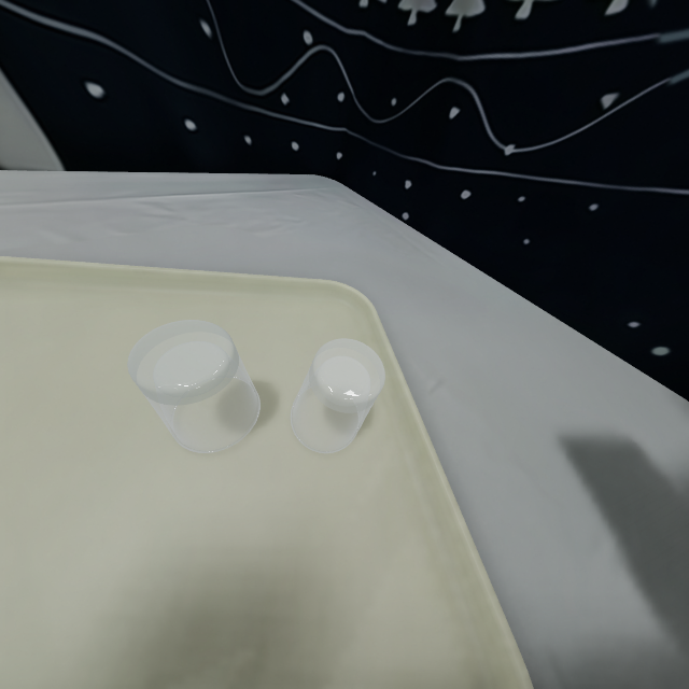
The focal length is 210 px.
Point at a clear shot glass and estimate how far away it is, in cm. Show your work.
Position in the image: (321, 405)
Opposite edges: (304, 380), (368, 412)
Span in the image = sqrt((368 - 304)**2 + (412 - 380)**2) = 72 px
True span ~ 2.4 cm
Depth = focal length * true span / span in the image = 210 * 2.4 / 72 = 7.0 cm
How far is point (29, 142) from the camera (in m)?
0.161
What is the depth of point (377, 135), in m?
0.287
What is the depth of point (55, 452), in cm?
7.2
